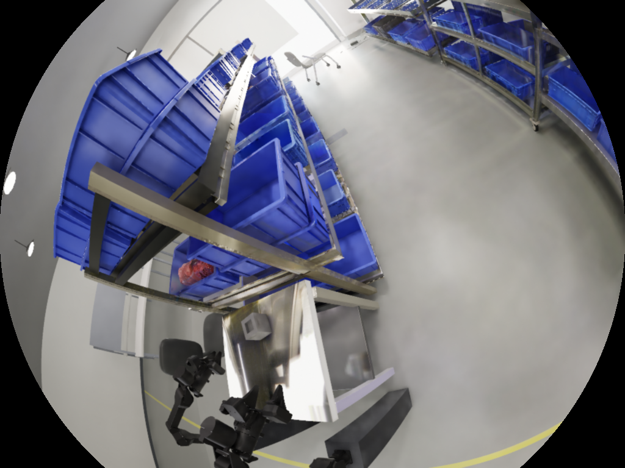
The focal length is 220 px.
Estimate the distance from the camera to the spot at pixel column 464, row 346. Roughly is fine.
It's 92 centimetres away.

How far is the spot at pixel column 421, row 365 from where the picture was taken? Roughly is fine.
Its depth is about 104 centimetres.

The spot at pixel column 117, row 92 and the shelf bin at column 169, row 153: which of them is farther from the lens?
It would be the shelf bin at column 169, row 153.

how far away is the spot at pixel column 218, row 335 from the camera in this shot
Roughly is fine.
Somewhere near 152 centimetres.

